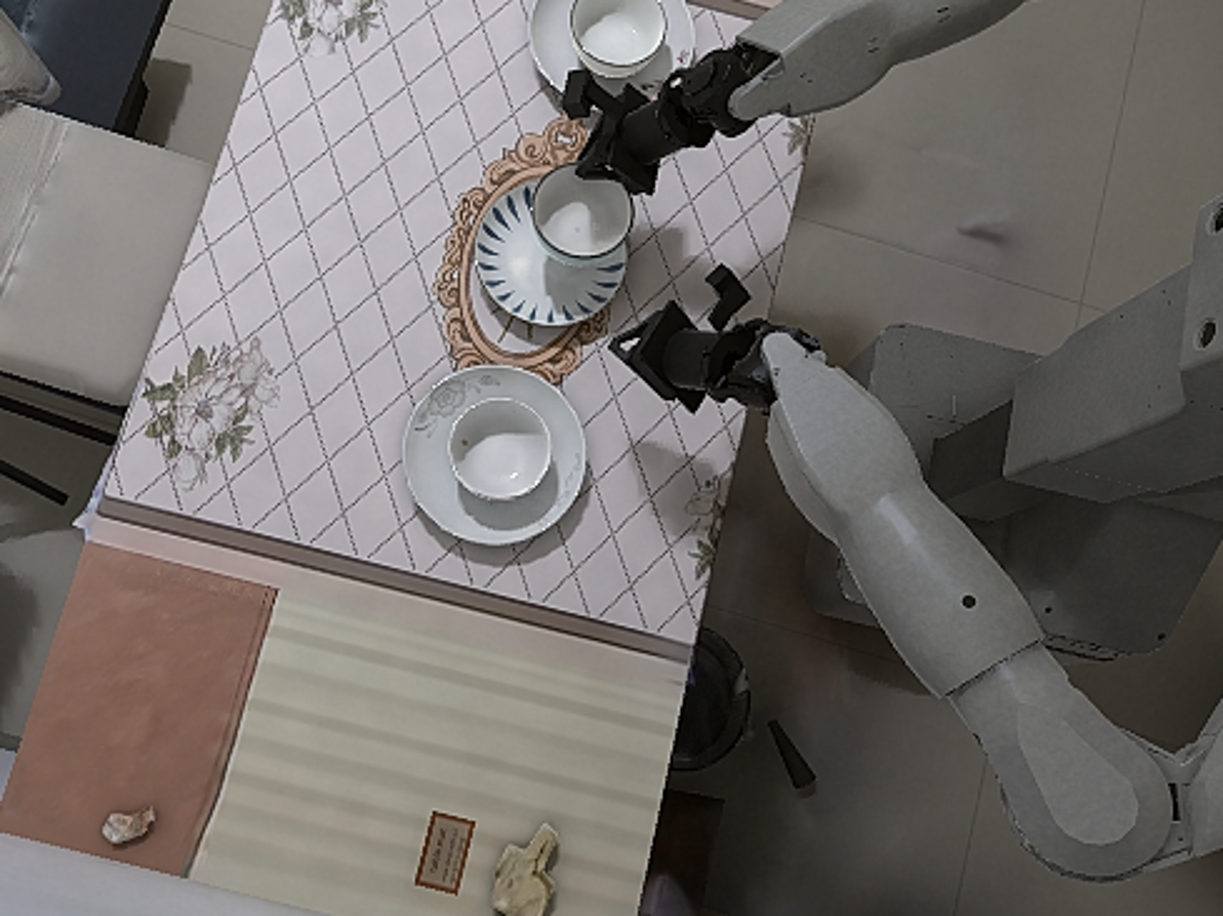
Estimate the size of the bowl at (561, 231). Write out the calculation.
Actual span ≈ 11.8 cm
Opposite edges: (533, 192), (627, 240)
Span in pixels = √((627 − 533)² + (240 − 192)²) = 106 px
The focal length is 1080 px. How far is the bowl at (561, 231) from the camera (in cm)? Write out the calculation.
Depth = focal length × actual span / span in pixels = 1080 × 11.8 / 106 = 120.2 cm
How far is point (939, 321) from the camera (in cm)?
213.5
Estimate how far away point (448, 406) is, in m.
1.261
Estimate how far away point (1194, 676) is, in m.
2.042
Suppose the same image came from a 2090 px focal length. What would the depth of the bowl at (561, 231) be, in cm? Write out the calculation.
Depth = focal length × actual span / span in pixels = 2090 × 11.8 / 106 = 232.7 cm
